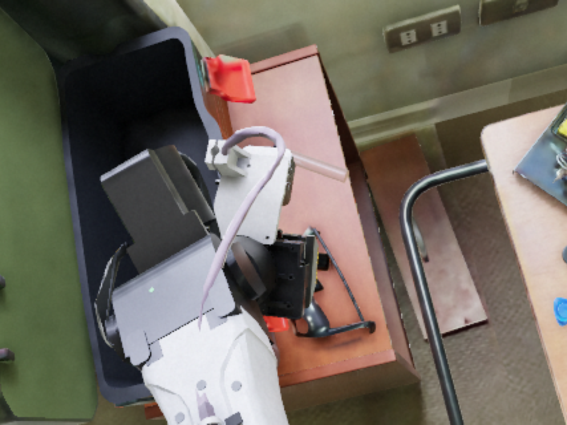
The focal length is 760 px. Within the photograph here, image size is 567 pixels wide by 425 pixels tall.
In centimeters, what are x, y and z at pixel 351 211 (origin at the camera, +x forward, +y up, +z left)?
(92.0, 0.1, -8.2)

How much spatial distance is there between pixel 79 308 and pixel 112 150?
0.845ft

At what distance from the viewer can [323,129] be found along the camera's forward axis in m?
0.95

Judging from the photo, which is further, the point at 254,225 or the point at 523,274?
the point at 523,274

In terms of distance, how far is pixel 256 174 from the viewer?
0.59 m

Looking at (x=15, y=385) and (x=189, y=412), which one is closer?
(x=189, y=412)

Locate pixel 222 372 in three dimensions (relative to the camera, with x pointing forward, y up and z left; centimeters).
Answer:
(37.2, -7.9, 3.0)

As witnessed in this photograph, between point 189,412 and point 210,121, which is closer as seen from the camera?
point 189,412

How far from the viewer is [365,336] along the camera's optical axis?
2.879 ft

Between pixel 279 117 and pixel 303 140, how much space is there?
4.6 centimetres

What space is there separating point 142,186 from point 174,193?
0.02m

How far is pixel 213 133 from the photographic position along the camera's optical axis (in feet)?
2.66

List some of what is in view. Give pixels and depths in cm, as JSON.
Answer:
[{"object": "blue pry pick", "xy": [566, 310], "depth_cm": 70.5}, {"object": "clear tube", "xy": [323, 166], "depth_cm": 92.6}, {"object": "soldering iron stand", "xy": [543, 156], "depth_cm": 73.1}]

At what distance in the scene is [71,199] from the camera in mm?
828

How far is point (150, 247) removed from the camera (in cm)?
47.5

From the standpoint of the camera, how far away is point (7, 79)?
754 mm

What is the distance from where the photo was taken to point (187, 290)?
0.41 metres

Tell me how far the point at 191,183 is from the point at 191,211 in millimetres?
40
